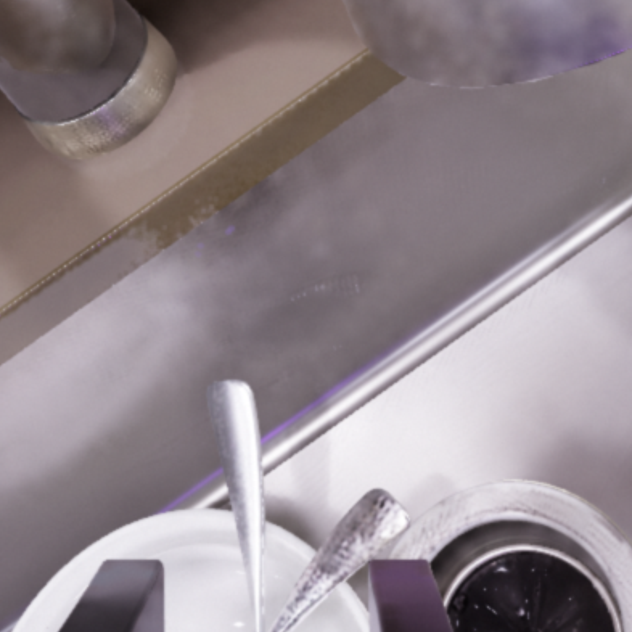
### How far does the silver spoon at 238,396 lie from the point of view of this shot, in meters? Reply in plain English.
The range from the camera to the silver spoon at 238,396 is 0.373 meters.

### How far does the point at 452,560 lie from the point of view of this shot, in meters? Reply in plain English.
The range from the camera to the point at 452,560 is 0.446 meters.

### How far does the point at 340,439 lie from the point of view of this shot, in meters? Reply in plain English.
The range from the camera to the point at 340,439 is 0.449 meters.

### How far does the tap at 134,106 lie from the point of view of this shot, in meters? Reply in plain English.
The range from the camera to the tap at 134,106 is 0.310 meters.

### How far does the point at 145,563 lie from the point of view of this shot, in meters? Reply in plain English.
The range from the camera to the point at 145,563 is 0.117 meters.

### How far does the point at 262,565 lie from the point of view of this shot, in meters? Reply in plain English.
The range from the camera to the point at 262,565 is 0.377 meters.

